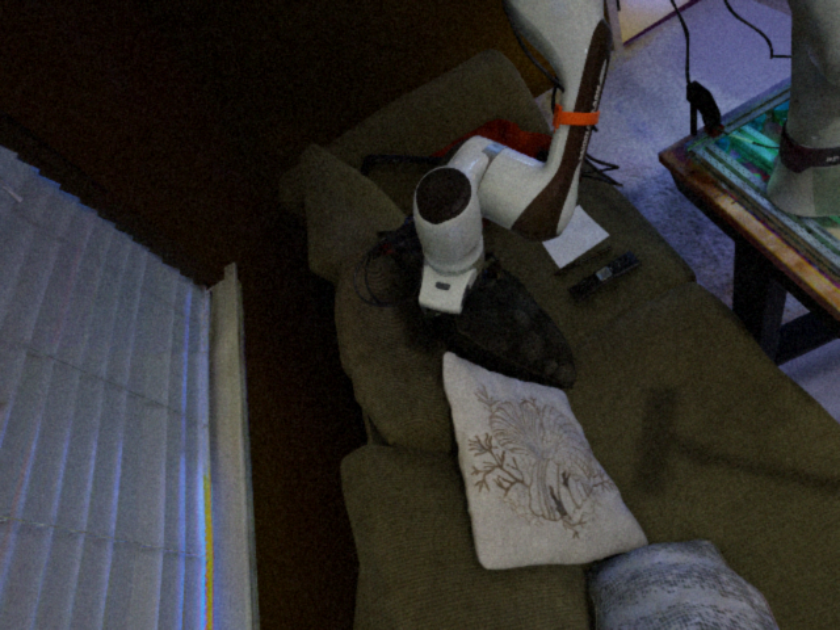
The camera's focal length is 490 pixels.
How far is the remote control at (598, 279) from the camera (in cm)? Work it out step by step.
Real size ≈ 19.4 cm
Edges: (572, 296), (635, 257)
Apparent size = √((635 − 572)² + (296 − 257)²) = 74 px
Distance = focal length × real size / apparent size = 490 × 19.4 / 74 = 128.5 cm
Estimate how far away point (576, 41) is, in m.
0.53
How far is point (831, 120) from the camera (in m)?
0.71
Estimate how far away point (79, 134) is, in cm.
112.9
